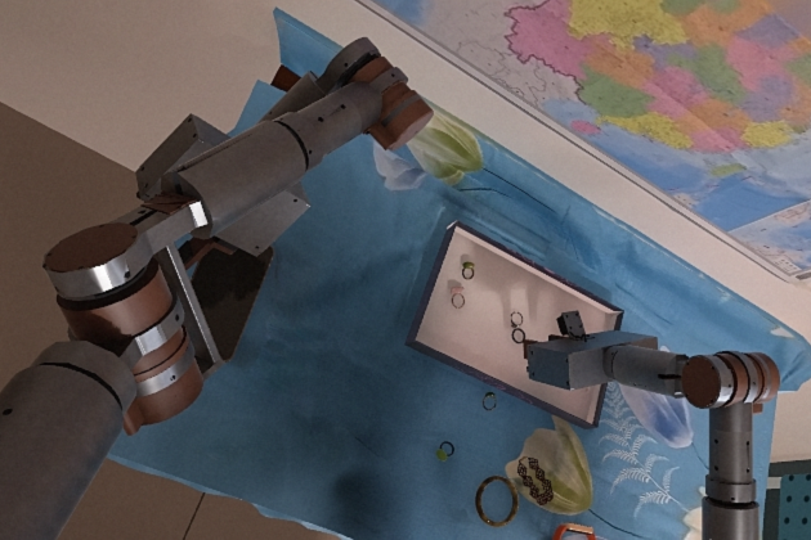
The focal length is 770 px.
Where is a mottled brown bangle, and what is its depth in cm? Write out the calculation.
Position in the image: (516, 502)
Edge pixels: (496, 475), (496, 526)
Apparent size = 526 - 475 = 51 px
True size: about 6.3 cm
Depth = focal length * true size / apparent size = 770 * 6.3 / 51 = 95.1 cm
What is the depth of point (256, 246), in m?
0.81
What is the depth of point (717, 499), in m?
0.81
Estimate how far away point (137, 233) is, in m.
0.54
